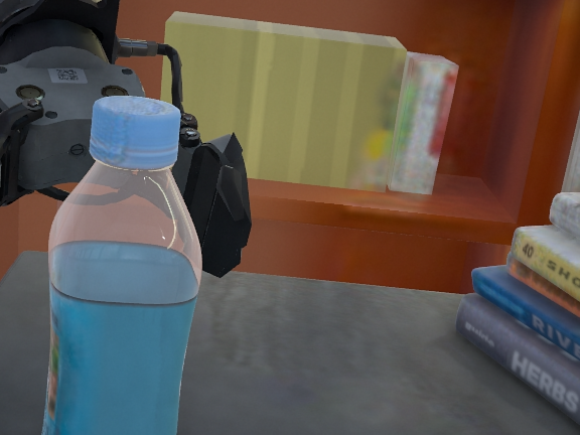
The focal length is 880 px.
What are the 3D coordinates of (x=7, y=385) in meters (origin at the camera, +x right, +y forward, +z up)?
(-0.142, 0.440, -0.084)

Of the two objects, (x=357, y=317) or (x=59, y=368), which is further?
(x=357, y=317)

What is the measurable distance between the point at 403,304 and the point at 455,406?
125mm

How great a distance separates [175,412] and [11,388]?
0.14 meters

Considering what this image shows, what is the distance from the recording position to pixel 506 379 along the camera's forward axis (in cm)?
51.2

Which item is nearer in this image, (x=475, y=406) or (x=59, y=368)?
(x=59, y=368)

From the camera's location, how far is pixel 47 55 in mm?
414

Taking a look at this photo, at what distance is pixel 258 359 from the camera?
497 millimetres

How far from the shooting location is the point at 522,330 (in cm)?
51.8

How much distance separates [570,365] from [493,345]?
0.177 feet

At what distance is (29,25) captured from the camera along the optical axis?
1.405 ft

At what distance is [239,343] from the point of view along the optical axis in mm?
512

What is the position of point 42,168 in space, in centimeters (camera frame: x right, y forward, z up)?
(-11.2, 39.8, 2.2)

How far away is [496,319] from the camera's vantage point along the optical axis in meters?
0.53

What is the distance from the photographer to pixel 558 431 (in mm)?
465

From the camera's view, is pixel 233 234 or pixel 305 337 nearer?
pixel 233 234
